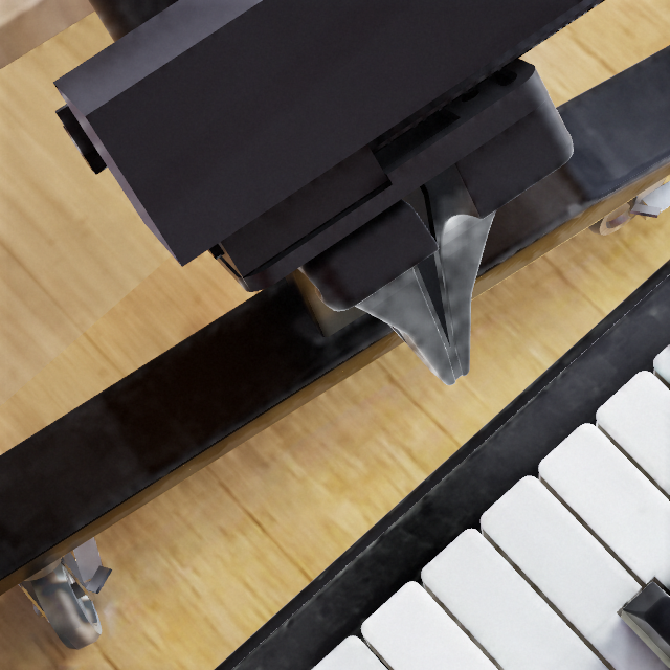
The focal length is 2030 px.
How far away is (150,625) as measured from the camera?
1.370m

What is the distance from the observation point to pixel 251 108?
0.272 m

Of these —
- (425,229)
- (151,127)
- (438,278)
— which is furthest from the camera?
(438,278)

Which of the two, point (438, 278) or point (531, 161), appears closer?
point (531, 161)

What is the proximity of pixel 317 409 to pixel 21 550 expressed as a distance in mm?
250

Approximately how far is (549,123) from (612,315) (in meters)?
0.301

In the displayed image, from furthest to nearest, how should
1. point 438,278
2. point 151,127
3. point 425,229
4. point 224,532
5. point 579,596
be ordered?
point 224,532 > point 579,596 > point 438,278 > point 425,229 > point 151,127

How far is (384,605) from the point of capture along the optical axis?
0.593 meters

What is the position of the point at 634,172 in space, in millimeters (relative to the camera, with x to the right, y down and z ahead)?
(190, -103, 1283)

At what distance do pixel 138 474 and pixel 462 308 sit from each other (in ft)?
2.813

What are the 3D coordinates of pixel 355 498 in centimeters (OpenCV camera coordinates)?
(1.4, 11.2, 137.9)

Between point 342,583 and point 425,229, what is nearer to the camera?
point 425,229

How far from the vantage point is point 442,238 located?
1.253 feet

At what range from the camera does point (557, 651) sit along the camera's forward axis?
1.915ft

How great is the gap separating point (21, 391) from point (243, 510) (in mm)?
186

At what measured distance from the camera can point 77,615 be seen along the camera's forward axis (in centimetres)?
131.5

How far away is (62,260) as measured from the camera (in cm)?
146.5

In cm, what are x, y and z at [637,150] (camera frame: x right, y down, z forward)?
(19.2, -11.8, 128.9)

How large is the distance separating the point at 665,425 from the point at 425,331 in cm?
20.3

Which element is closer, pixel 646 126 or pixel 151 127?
pixel 151 127

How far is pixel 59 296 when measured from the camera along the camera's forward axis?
57.33 inches

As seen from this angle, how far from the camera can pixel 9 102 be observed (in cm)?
151.2

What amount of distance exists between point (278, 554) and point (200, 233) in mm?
1110
